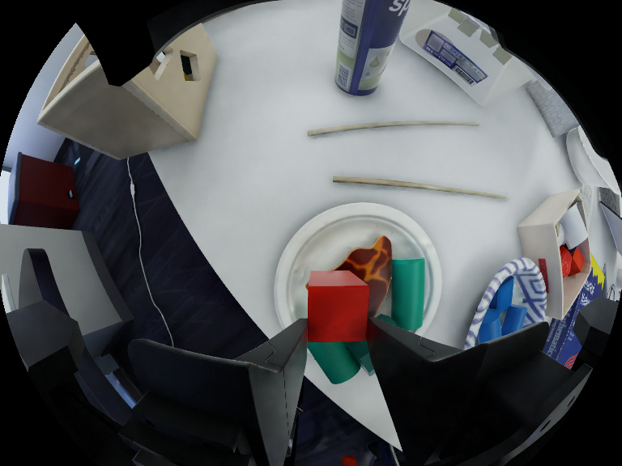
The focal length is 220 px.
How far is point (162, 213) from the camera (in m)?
0.964
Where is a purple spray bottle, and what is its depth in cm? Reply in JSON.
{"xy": [359, 30], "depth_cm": 11.0}
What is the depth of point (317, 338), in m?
0.097
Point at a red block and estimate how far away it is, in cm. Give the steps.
Position in the image: (344, 313)
Edge pixels: (307, 306), (368, 306)
Apparent size = 368 - 307 = 61 px
Real size ≈ 2.9 cm
Distance from the camera = focal length * real size / apparent size = 220 * 2.9 / 61 = 10.5 cm
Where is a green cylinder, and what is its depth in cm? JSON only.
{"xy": [402, 273], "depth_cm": 16.1}
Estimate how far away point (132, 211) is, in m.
0.970
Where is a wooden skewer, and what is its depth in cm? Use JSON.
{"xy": [348, 180], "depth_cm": 18.9}
